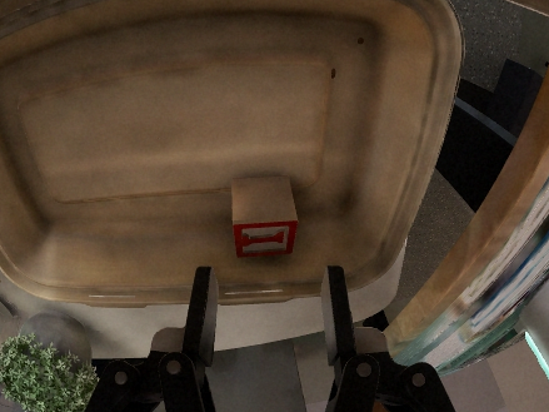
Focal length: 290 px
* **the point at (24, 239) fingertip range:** 16.0 centimetres
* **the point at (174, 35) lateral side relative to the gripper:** Left
